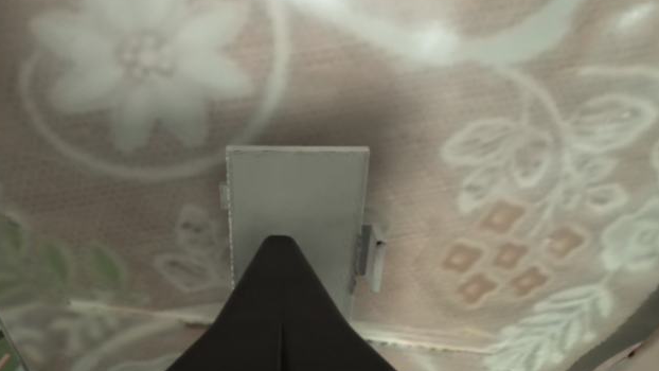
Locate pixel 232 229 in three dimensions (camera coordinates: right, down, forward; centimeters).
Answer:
(-1.7, 0.8, 10.0)

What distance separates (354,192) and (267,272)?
26mm

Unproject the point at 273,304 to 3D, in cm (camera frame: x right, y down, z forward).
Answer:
(-0.7, 1.4, 6.8)

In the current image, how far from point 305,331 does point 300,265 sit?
2.0cm

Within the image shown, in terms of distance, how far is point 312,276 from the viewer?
77 millimetres

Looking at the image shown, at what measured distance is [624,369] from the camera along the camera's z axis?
0.146m

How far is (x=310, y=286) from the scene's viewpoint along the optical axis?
0.242 feet

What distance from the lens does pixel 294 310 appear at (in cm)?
6.7

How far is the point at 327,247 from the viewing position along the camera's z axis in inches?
4.09

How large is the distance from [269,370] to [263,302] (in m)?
0.015

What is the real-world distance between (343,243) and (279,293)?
34mm

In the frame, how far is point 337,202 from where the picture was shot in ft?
0.323

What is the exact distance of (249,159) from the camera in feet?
0.303

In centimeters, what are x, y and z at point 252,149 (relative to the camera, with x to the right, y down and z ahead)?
(-1.2, -0.6, 9.2)

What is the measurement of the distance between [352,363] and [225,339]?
0.013 m

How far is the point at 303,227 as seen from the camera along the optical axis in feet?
0.331

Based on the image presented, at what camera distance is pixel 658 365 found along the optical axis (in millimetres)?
140
